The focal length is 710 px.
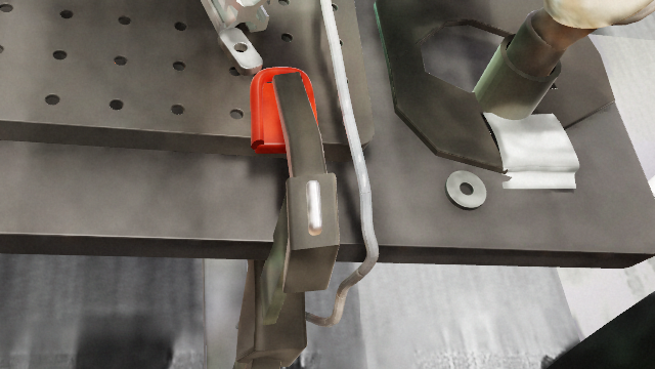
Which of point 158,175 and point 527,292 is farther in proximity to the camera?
point 527,292

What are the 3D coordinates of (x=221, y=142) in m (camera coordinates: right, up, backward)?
(-0.046, 0.018, -0.306)

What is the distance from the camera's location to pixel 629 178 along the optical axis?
36.3cm

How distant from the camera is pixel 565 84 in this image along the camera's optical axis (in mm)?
386

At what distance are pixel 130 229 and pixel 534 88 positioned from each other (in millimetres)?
198

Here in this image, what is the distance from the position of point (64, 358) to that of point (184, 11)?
0.877 metres

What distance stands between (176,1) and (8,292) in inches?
36.12

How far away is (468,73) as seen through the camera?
1.249ft

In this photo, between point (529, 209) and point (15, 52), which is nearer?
point (15, 52)

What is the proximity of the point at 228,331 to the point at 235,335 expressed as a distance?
0.49 inches

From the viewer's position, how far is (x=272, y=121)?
306 mm

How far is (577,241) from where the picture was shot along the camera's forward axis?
0.332 meters

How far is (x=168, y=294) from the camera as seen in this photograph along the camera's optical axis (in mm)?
1170

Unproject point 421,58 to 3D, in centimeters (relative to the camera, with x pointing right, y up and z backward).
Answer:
(4.9, 6.6, -37.1)

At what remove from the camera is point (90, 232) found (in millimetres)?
277

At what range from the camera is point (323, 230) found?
249 mm

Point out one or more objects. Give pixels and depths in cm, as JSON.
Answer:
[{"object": "steel washer", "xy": [477, 182], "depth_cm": 33.4}, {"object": "small metal plate", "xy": [244, 60], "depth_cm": 32.2}]
